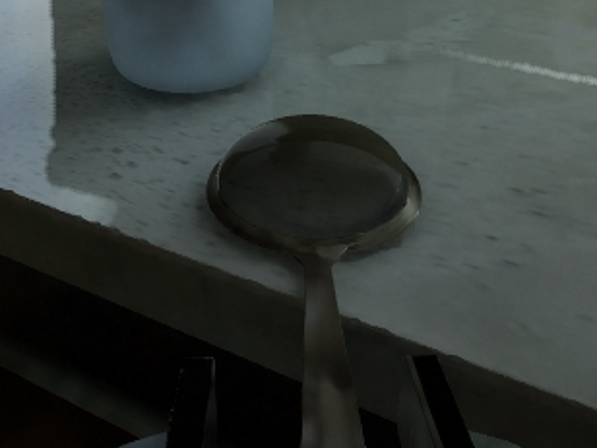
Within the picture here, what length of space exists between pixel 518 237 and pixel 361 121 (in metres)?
0.099

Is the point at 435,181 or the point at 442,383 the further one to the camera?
the point at 435,181

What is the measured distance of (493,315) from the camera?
0.704ft

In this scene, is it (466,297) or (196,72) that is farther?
(196,72)

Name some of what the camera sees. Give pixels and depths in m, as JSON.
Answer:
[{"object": "small strainer", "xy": [349, 208], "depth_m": 0.235}]

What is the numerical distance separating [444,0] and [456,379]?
0.316 metres

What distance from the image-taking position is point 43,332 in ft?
1.106

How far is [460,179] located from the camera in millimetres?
279

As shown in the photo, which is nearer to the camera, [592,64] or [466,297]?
[466,297]

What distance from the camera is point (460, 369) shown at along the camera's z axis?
200 mm

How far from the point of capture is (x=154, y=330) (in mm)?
290

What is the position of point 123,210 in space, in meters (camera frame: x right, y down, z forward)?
(-0.064, -0.005, 0.256)

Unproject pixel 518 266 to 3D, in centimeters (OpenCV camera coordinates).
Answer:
(7.1, 1.4, 23.4)

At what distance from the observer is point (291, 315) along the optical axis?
223mm

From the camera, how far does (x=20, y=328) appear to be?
347mm

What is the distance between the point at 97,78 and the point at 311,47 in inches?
4.52

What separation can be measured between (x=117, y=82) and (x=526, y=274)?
0.217 m

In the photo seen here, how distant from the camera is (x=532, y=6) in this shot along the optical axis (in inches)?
17.66
